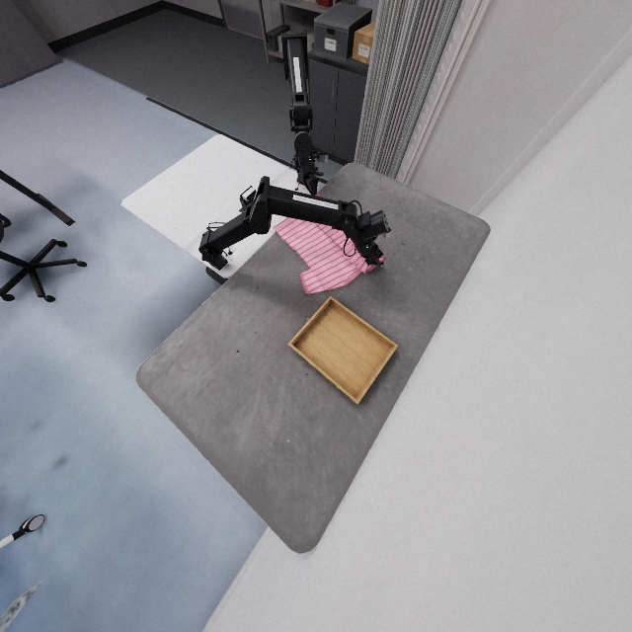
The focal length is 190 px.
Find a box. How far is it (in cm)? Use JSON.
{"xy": [328, 350], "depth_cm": 65.1}
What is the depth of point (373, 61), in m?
1.14
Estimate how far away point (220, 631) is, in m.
0.73
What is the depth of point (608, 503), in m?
0.15
